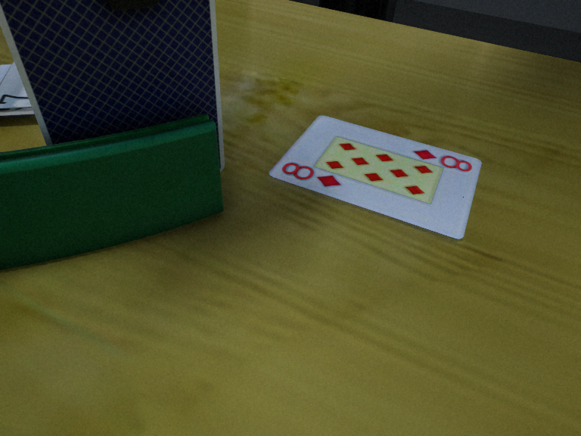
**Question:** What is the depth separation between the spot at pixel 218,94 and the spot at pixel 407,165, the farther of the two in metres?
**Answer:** approximately 0.040 metres

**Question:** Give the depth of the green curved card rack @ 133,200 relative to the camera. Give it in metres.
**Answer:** approximately 0.150 metres

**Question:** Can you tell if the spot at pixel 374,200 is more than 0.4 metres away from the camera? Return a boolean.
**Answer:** false

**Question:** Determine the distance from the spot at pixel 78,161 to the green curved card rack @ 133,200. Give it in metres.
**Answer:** approximately 0.023 metres

